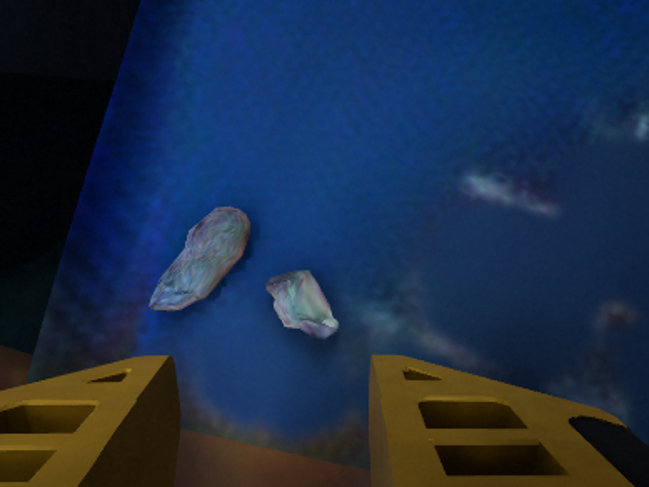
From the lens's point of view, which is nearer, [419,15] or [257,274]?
[257,274]

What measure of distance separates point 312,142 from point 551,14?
0.077 metres

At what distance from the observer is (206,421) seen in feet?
0.505

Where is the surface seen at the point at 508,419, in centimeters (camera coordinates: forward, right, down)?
(7.8, 2.1, 2.0)

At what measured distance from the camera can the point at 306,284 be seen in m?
0.157

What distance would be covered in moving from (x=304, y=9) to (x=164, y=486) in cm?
13.7

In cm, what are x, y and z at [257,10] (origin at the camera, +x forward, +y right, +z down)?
(18.6, -1.9, -6.5)

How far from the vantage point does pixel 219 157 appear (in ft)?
0.568

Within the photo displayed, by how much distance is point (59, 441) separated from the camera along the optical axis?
0.220 feet

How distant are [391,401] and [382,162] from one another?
0.103 meters

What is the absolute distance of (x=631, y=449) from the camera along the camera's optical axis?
0.212ft

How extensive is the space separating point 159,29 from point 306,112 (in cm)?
4.8

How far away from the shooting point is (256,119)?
0.176 meters

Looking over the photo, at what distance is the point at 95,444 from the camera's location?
66 mm

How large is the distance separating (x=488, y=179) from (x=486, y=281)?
2.7 centimetres

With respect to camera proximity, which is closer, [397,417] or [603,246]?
[397,417]

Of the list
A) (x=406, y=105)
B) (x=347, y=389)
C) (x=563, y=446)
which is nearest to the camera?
(x=563, y=446)

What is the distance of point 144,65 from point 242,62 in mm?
27

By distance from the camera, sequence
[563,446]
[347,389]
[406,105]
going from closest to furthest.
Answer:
[563,446] → [347,389] → [406,105]

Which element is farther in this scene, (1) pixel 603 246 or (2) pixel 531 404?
(1) pixel 603 246

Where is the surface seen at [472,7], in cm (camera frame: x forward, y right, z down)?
(18.7, 4.1, -6.6)

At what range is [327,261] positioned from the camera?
16.5 cm

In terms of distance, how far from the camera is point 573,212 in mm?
170
